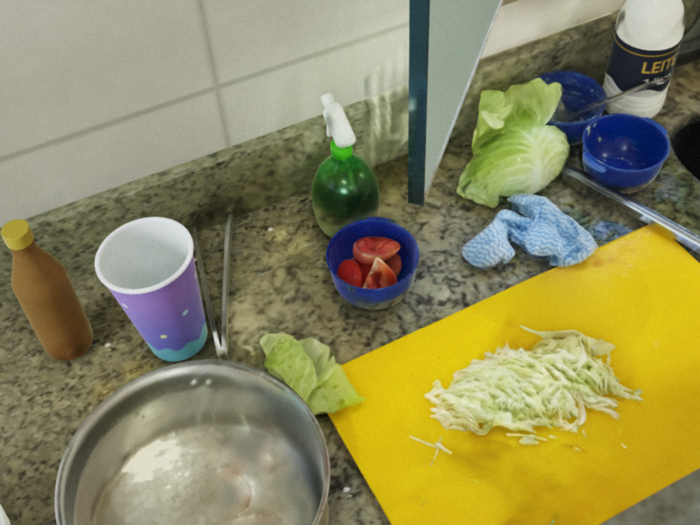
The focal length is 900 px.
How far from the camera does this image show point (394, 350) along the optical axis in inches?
40.78

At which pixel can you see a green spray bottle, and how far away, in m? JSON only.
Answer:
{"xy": [338, 206], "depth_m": 1.096}

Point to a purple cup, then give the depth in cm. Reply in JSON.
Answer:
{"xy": [152, 260], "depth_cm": 102.2}

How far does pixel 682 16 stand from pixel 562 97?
7.76 inches

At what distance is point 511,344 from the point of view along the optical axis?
1034 millimetres

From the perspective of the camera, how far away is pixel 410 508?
35.89 inches

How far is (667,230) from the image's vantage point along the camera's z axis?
1122mm

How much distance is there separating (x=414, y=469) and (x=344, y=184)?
1.151ft

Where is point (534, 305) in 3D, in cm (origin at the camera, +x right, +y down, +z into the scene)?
(22.0, 5.2, 106.8)

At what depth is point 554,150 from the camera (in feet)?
3.808

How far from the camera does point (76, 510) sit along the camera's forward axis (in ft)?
2.812

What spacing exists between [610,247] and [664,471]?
0.999 feet

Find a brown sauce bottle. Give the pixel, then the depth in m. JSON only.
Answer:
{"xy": [52, 318], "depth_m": 0.990}

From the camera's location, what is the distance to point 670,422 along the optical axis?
961 mm

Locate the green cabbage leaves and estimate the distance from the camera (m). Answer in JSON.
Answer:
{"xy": [528, 145], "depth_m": 1.139}

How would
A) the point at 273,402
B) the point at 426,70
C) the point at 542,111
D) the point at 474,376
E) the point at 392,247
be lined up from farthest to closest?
the point at 542,111 → the point at 392,247 → the point at 474,376 → the point at 273,402 → the point at 426,70

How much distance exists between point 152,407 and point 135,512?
0.359ft

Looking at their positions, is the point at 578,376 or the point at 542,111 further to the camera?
the point at 542,111

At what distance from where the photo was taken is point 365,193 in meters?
1.097

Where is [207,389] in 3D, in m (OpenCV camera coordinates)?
(-0.149, 0.133, 0.936)
